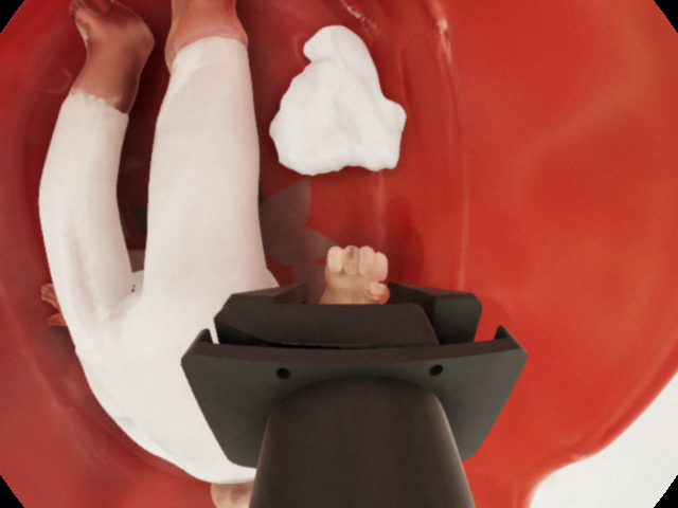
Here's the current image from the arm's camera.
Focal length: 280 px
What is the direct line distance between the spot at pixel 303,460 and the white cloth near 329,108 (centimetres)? 16.1
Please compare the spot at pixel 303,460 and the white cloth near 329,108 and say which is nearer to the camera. spot at pixel 303,460
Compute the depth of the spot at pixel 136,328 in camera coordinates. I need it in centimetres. 10.4
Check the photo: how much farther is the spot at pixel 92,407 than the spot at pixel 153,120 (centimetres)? 3.4
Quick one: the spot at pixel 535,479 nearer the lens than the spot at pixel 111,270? No.
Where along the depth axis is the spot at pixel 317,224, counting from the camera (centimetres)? 19.5
